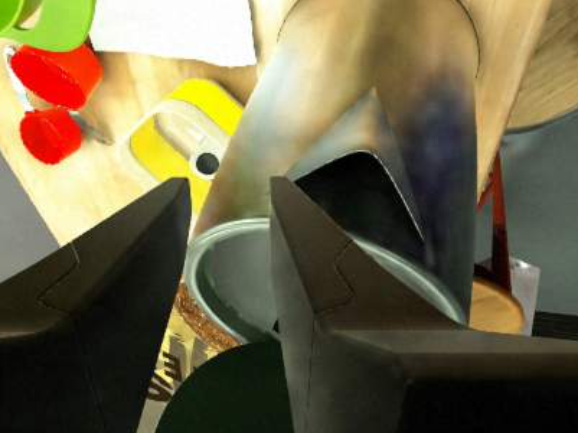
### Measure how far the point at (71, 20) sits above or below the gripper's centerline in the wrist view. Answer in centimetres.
up by 0.9 centimetres

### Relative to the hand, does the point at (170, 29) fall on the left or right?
left

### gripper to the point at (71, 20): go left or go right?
left

